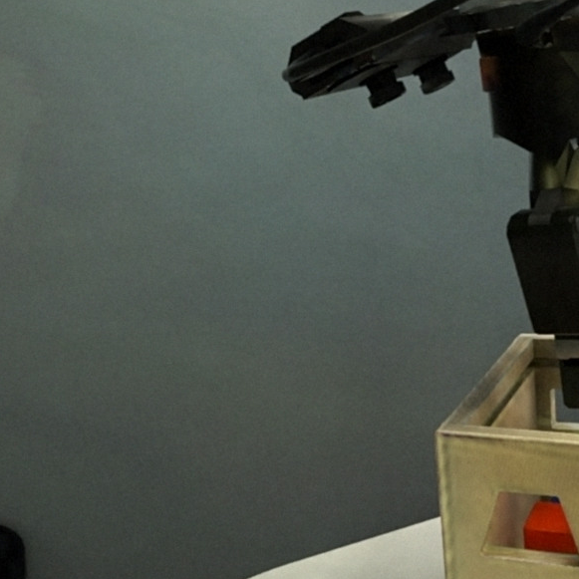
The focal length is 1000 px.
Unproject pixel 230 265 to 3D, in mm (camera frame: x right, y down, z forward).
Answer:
(-98, -40, 1688)

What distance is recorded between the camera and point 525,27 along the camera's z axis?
38.3cm

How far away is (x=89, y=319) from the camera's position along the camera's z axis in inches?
63.92

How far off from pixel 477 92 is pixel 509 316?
1.418ft

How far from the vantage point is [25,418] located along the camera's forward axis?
5.312 feet

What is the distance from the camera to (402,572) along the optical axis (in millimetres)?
587

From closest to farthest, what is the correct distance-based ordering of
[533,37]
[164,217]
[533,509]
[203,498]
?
[533,37]
[533,509]
[164,217]
[203,498]

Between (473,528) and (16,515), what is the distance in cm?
134.8

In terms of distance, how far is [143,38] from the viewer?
1567 millimetres

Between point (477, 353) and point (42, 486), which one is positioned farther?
point (477, 353)

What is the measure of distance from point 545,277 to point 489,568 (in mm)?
128

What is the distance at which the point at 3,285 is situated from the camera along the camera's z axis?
156.8cm

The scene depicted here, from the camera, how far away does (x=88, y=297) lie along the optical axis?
1.616 m

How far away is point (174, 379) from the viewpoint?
169.3 cm

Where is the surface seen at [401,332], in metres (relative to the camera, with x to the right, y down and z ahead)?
(0.205, 0.079, 1.826)

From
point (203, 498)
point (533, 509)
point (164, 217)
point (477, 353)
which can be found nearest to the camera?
point (533, 509)

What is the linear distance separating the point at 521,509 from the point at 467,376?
139.6 cm

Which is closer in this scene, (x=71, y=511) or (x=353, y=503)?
(x=71, y=511)

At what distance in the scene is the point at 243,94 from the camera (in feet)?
5.377

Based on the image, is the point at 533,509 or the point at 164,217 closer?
the point at 533,509

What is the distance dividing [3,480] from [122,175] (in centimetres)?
51.7

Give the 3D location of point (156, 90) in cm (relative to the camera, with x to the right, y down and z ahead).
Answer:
(-20.8, -31.4, 159.0)

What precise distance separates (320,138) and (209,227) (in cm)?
24.3
